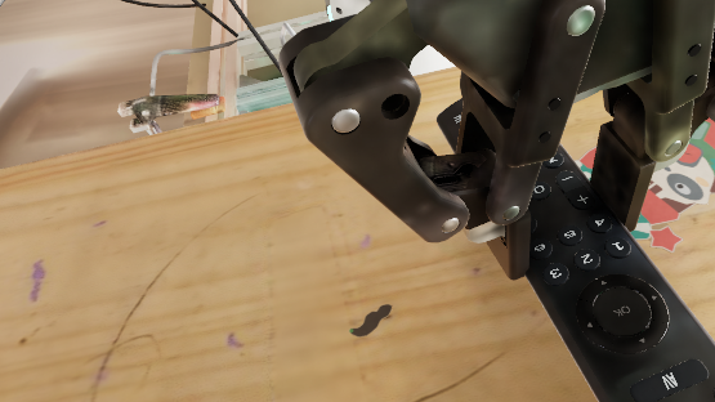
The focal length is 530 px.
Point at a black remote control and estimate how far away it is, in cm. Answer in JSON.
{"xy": [643, 349], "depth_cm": 15.2}
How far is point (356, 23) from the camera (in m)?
0.104
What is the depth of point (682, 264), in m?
0.225
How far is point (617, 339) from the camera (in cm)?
15.5
